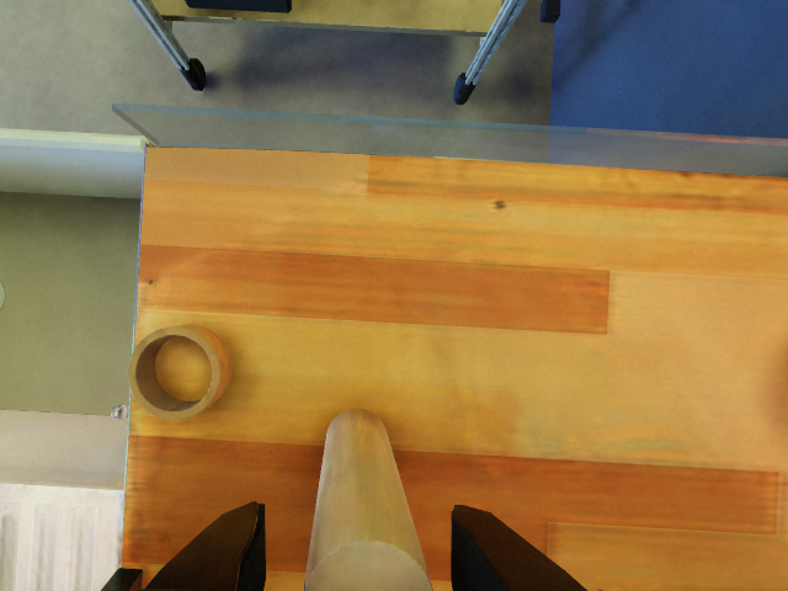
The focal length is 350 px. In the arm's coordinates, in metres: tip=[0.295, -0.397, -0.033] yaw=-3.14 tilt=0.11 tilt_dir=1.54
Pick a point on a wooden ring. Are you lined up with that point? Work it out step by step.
Wooden ring: at (218, 353)
Spot straight below the gripper: (353, 449)
Gap right in the picture ≈ -0.059 m
Gap up in the picture ≈ 0.047 m
Picture right, in the arm's axes = (cos(yaw), sin(yaw)) = (cos(-3.14), sin(-3.14)) = (-1.000, -0.002)
Picture up, in the arm's axes = (-sin(yaw), cos(yaw)) = (0.002, -1.000)
Move = gap right * picture right + gap up * picture up = -0.059 * (-1.000, -0.002) + 0.047 * (0.002, -1.000) = (0.059, -0.047) m
New position = tip + move = (0.295, -0.397) + (0.059, -0.047) = (0.354, -0.444) m
Length of the move = sqrt(0.059^2 + (-0.047)^2) = 0.075 m
Lined up (within 0.02 m)? 0.075 >= 0.02, so no
